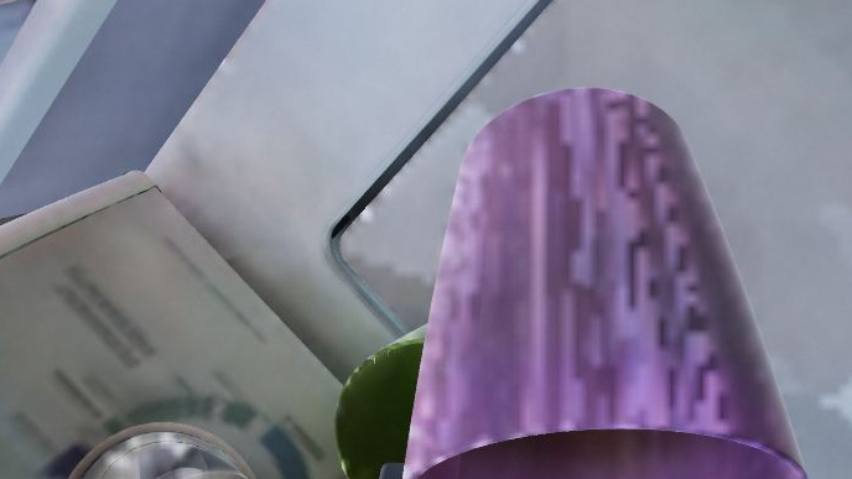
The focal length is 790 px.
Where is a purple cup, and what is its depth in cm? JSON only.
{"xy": [528, 391], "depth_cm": 12.6}
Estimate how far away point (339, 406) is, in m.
0.27
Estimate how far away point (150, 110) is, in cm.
48.8
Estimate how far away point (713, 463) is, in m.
0.17
